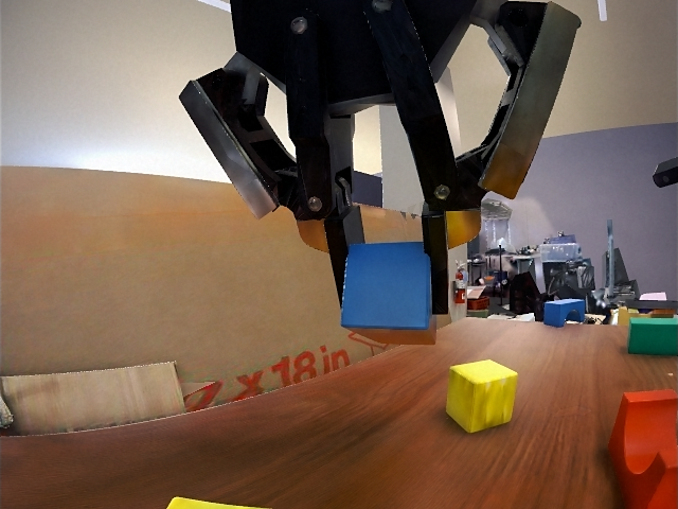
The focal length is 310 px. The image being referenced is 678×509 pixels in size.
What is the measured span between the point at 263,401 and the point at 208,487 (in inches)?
3.47

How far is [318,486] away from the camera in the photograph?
0.099 metres

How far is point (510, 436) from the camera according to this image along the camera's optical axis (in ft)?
0.393

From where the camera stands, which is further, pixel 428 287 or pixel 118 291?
pixel 118 291

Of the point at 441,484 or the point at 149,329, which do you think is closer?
the point at 441,484

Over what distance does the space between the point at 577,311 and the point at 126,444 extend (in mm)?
468

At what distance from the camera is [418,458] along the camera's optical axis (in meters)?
0.115

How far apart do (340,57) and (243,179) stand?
0.051m

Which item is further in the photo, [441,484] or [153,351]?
[153,351]

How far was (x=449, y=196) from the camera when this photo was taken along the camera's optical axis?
0.272 feet

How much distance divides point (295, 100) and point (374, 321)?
0.071 meters

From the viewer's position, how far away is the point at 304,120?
0.273ft

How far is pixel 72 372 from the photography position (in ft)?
0.408

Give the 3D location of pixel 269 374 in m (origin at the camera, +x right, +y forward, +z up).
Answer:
(-0.054, 0.222, -0.093)

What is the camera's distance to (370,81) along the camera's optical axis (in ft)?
0.259

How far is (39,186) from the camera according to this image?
0.133 metres

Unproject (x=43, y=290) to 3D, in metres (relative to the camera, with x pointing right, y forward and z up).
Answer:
(-0.182, 0.126, -0.022)
